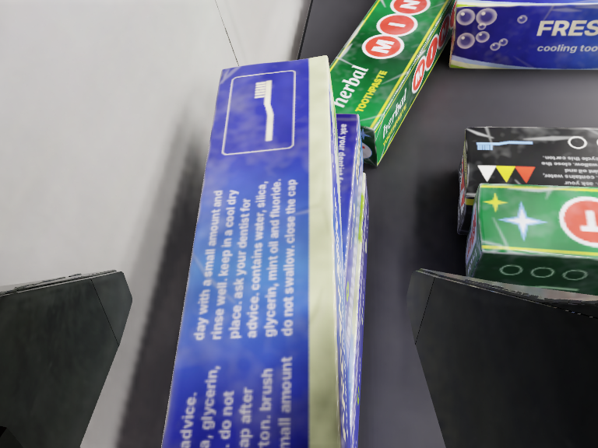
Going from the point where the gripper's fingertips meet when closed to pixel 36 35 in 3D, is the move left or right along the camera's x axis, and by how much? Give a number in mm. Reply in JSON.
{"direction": "left", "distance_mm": 69}

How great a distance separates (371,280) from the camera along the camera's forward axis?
26.0cm

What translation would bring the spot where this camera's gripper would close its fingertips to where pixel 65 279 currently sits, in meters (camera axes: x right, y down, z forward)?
(-0.038, 0.001, -0.026)

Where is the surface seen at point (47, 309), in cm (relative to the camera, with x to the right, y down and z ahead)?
(-4.6, 1.6, 8.8)

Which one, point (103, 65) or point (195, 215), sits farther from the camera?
point (195, 215)

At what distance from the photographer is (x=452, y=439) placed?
9.7cm

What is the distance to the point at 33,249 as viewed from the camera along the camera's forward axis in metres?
0.142

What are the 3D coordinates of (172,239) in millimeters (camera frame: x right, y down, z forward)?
(-59, 7, 222)

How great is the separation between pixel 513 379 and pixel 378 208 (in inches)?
8.55

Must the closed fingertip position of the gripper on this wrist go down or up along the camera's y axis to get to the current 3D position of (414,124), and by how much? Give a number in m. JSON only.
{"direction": "up", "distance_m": 0.076}

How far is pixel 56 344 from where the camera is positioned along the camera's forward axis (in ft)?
0.298

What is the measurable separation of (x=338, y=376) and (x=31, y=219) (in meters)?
0.100

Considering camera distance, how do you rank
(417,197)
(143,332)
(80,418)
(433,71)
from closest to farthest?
(80,418), (143,332), (417,197), (433,71)

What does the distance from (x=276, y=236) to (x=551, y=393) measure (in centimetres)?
10.6

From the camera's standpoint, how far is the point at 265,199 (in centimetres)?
16.7

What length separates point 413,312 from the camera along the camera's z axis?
122 mm

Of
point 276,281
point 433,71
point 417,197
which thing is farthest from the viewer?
point 433,71

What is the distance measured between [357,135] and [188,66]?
9.0 centimetres

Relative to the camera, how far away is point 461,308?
0.295 feet

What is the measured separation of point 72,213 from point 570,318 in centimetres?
14.7

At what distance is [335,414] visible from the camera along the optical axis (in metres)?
0.124

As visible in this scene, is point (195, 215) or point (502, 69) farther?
point (502, 69)

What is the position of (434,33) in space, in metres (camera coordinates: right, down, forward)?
(0.090, -0.126, 0.317)

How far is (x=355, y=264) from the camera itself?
222 mm

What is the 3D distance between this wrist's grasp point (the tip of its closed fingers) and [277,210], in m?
0.044

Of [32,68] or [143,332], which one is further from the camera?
[143,332]

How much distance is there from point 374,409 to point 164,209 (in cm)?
13.3
